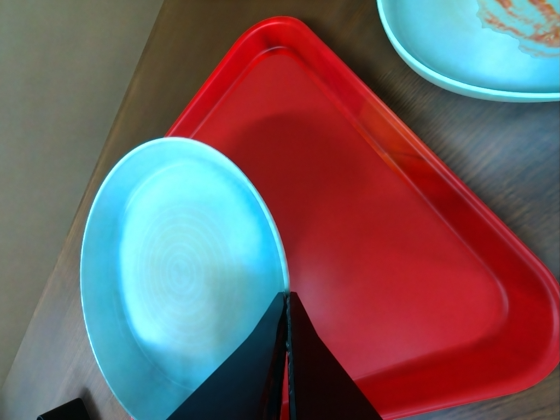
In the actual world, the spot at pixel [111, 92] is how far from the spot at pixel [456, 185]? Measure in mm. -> 409
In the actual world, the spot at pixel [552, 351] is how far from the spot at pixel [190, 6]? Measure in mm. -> 411
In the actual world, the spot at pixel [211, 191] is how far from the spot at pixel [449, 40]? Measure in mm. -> 179
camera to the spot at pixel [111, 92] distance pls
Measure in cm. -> 27.1
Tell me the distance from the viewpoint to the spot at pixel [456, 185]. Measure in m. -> 0.103
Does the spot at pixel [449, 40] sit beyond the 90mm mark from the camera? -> Yes
